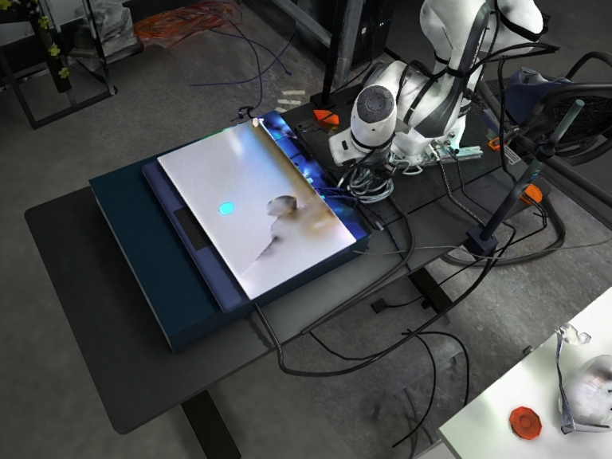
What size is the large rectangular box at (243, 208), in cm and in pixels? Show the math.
Real span ~ 29.8 cm
Endpoints: (184, 243), (302, 175)
Span in the image = sqrt((302 - 184)**2 + (243 - 175)**2) = 136 px
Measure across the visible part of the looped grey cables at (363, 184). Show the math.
Real span ~ 10.4 cm
Endpoints: (349, 178), (388, 195)
Span in the image = sqrt((388 - 349)**2 + (195 - 178)**2) = 43 px
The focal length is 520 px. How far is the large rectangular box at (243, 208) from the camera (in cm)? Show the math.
Depth = focal length * real span / span in the image = 520 * 29.8 / 136 = 113.9 cm
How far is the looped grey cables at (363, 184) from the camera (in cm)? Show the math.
Depth = focal length * real span / span in the image = 520 * 10.4 / 43 = 125.8 cm
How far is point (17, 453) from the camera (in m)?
1.587
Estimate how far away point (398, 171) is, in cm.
135.1
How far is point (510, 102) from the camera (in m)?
1.802
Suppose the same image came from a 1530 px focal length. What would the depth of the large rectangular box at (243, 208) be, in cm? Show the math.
Depth = focal length * real span / span in the image = 1530 * 29.8 / 136 = 335.2 cm
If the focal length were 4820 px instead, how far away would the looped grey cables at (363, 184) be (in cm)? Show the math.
Depth = focal length * real span / span in the image = 4820 * 10.4 / 43 = 1165.8 cm
